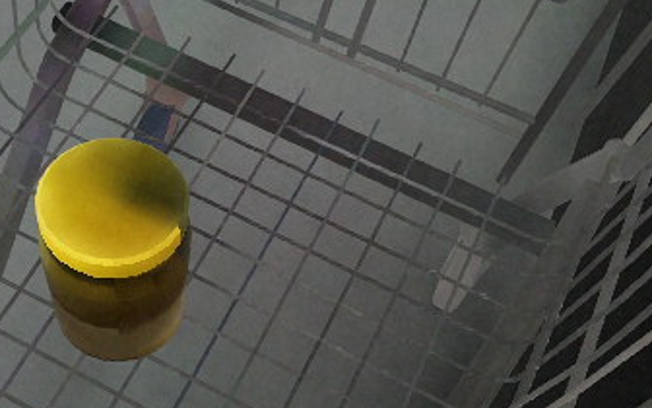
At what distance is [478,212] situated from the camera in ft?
1.561

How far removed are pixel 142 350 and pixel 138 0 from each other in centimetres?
26.9

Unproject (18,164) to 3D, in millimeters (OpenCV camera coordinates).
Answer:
(-208, -27, 473)

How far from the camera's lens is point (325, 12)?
0.462m

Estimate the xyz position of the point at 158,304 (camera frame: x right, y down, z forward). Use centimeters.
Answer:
(-7.6, 4.5, 32.1)

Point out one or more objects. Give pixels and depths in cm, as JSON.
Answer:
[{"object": "jar", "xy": [99, 199], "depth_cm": 29.4}]

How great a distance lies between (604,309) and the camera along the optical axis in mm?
341

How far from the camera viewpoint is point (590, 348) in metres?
0.340

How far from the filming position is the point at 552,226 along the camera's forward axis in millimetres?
498

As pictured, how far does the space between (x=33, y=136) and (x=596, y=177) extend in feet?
1.256

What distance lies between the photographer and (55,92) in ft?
1.512

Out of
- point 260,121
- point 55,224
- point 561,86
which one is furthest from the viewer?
point 260,121

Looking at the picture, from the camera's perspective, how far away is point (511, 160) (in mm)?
487

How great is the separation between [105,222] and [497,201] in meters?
0.294

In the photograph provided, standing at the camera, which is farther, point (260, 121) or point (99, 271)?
point (260, 121)

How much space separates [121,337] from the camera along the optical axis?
0.334m

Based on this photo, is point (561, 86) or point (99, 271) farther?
point (561, 86)

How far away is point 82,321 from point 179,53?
235 mm
